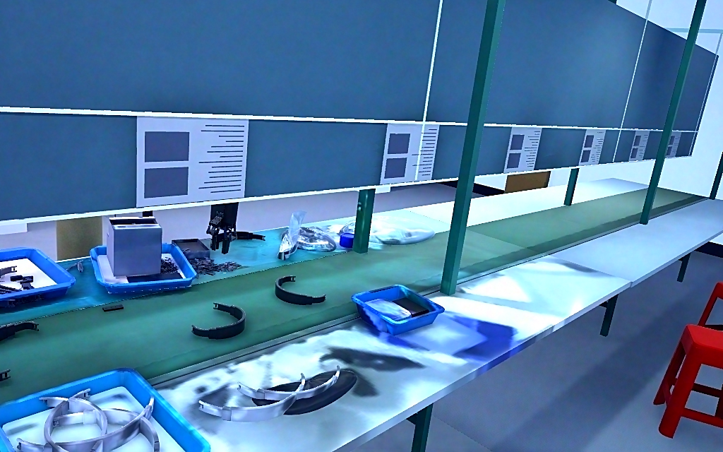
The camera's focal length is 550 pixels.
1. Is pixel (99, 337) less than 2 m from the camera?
Yes
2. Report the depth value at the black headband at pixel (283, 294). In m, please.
About 1.66 m
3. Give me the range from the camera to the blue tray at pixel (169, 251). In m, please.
About 1.92 m
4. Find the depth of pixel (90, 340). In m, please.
About 1.32 m
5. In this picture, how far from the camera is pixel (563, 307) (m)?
About 1.88 m
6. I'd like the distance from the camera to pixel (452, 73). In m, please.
About 2.01 m
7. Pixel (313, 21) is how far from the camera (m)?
About 1.49 m
